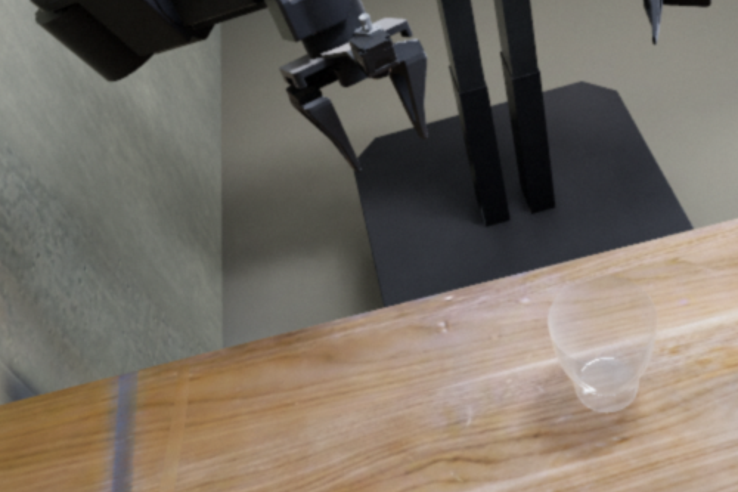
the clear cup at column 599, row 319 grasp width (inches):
4
